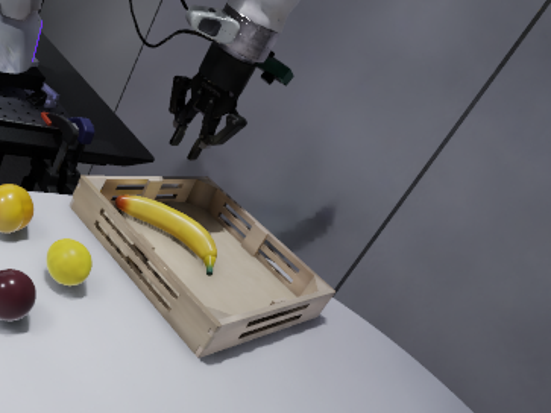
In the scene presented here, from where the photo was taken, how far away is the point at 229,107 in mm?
834

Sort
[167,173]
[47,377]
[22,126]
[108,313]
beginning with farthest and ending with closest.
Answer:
[167,173] > [22,126] > [108,313] > [47,377]

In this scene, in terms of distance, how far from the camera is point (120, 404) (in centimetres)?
52.9

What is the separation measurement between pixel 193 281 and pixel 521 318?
2.714 ft

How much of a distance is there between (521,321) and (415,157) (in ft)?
1.412

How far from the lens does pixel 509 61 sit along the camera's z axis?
1346 millimetres

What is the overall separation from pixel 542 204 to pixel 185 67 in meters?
1.212

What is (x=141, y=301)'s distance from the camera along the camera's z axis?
2.238ft

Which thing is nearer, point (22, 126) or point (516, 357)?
point (22, 126)

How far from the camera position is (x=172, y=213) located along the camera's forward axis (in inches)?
32.86

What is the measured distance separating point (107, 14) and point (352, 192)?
4.670 feet

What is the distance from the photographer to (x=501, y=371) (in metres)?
1.327

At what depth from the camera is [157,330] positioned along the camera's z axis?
65.2 centimetres

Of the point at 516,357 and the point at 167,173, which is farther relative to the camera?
the point at 167,173

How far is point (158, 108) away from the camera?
2082 mm

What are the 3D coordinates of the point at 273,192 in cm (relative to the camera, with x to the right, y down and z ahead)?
(-1.2, -4.4, 172.7)

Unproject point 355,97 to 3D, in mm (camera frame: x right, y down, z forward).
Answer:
(202, -288, 1570)
